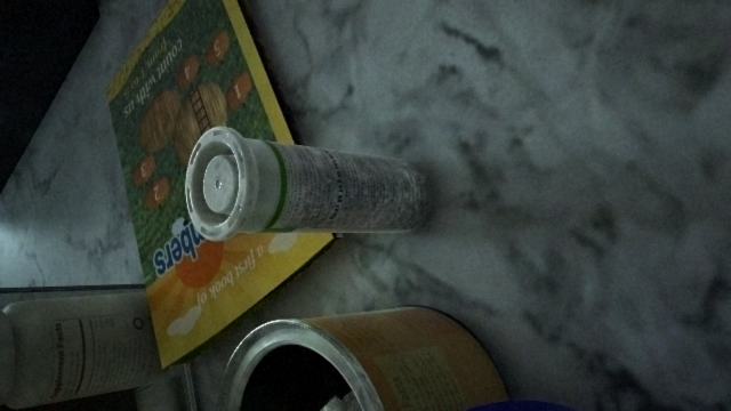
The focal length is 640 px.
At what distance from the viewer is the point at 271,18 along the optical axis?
0.319 m

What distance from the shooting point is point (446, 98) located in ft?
0.789

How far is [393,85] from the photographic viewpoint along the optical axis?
25.9 cm

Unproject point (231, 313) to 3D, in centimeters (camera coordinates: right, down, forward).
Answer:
(-6.5, 5.2, 31.0)

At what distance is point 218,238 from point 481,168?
96mm

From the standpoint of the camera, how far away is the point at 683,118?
7.12 inches

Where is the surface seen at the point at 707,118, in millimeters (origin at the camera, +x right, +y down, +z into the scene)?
(94, -24, 177)

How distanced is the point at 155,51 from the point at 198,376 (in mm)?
189

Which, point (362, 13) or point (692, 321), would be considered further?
point (362, 13)

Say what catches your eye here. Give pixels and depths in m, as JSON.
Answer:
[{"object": "small cylindrical container", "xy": [362, 202], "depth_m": 0.216}]

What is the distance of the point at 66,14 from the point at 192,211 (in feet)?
1.059

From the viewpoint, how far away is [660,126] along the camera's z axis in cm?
18.5

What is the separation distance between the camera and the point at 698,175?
0.583ft

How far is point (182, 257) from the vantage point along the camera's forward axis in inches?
13.34

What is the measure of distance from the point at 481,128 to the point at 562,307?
68mm

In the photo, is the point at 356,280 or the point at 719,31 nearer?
the point at 719,31

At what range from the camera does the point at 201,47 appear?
348mm

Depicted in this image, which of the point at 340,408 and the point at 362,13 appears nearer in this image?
the point at 340,408
